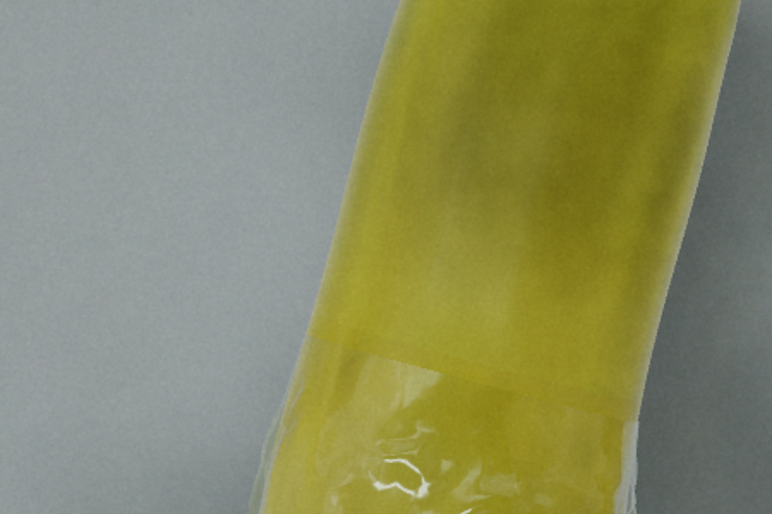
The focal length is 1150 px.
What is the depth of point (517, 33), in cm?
9.8
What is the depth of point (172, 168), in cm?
20.6
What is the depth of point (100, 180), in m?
0.210
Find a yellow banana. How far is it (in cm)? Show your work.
Location: (575, 146)
Edge pixels: (368, 97), (703, 164)
Apparent size = sqrt((703 - 368)^2 + (164 - 97)^2) = 342 px
True size ≈ 3.1 cm
Depth = focal length * true size / apparent size = 1150 * 3.1 / 342 = 10.4 cm
